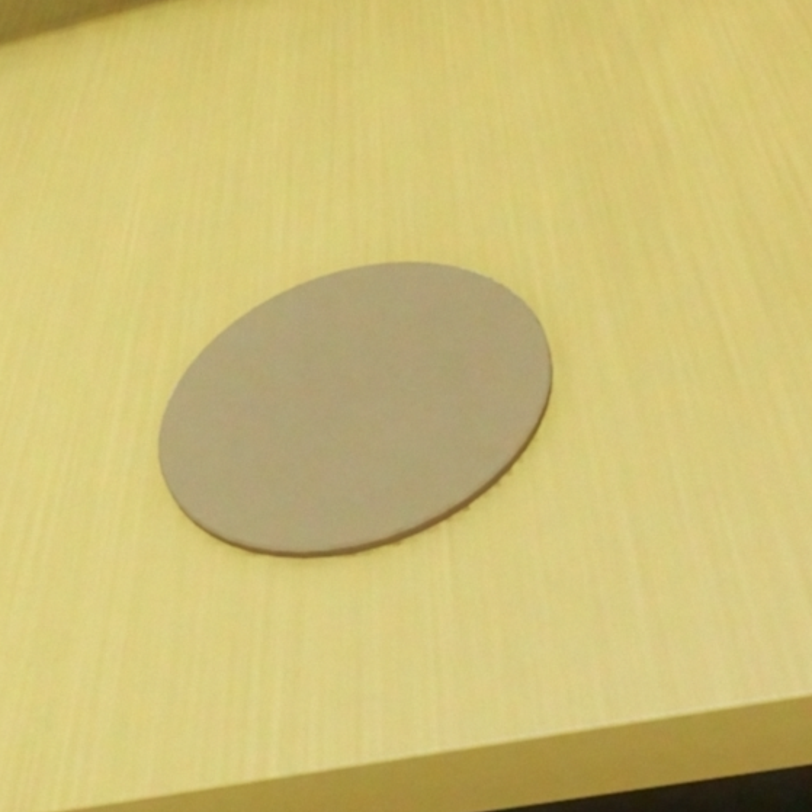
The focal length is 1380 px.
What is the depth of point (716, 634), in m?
0.280
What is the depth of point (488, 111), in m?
0.446
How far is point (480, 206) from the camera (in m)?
0.410
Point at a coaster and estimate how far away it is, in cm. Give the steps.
Pixel: (376, 359)
Opposite edges: (164, 482), (547, 338)
Apparent size = sqrt((547 - 164)^2 + (482 - 338)^2) = 409 px
Real size ≈ 10.5 cm
Depth = focal length * real size / apparent size = 1380 * 10.5 / 409 = 35.4 cm
